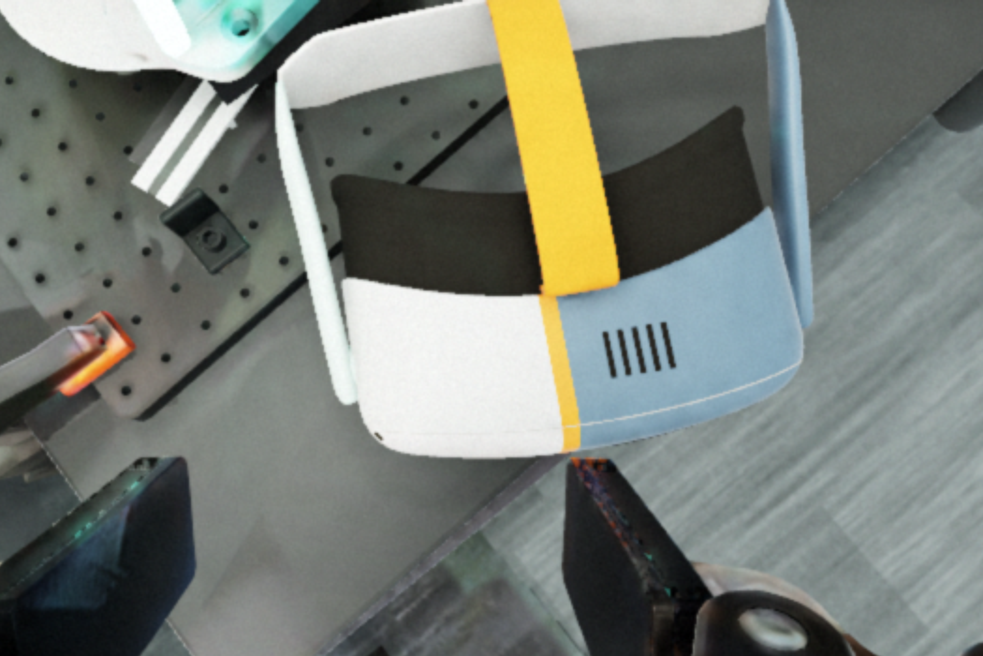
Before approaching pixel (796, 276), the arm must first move 146mm right and 26mm up.
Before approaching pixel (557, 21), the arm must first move 52mm right and 117mm up.
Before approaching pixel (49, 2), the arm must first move 147mm left and 133mm up.
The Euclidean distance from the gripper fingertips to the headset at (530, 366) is 110mm.
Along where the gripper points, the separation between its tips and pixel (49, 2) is 165mm.
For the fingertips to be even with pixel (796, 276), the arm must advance 131mm.
